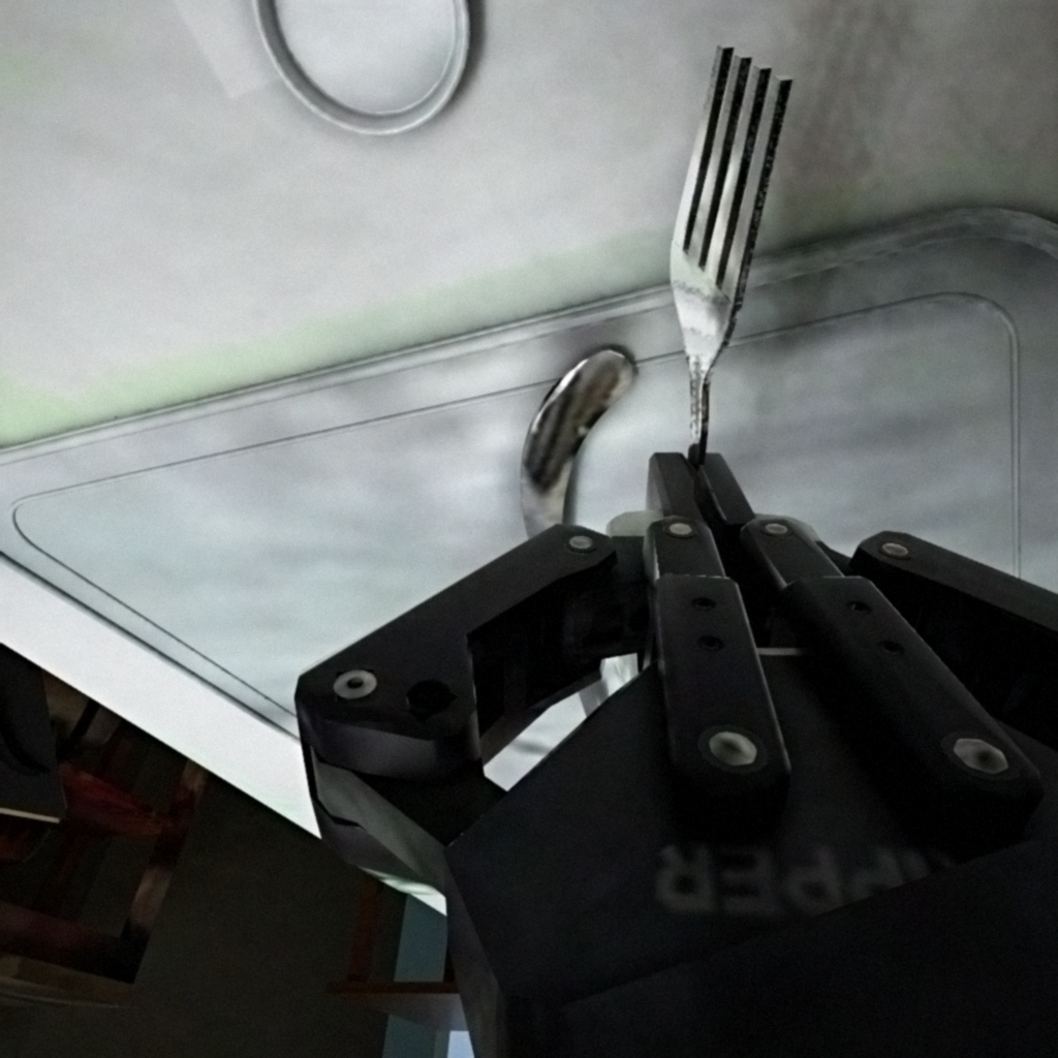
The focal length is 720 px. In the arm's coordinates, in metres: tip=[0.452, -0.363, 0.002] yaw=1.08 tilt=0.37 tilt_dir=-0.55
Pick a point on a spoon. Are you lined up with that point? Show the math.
Spoon: at (549, 485)
Where the gripper would land: (665, 362)
Offset right in the image ~ -0.031 m
Offset up in the image ~ -0.042 m
Image right, in the arm's axes = (cos(yaw), sin(yaw)) = (cos(1.08), sin(1.08)) = (0.471, 0.882)
Image up, in the arm's axes = (-sin(yaw), cos(yaw)) = (-0.882, 0.471)
Move = offset right * image right + offset up * image up = -0.031 * (0.471, 0.882) + (-0.042) * (-0.882, 0.471) = (0.022, -0.047) m
Goal = tip + move = (0.452, -0.363) + (0.022, -0.047) = (0.474, -0.410) m
Distance to move = sqrt(0.022**2 + (-0.047)**2) = 0.052 m
Lined up (within 0.02 m)? 0.052 >= 0.02, so no
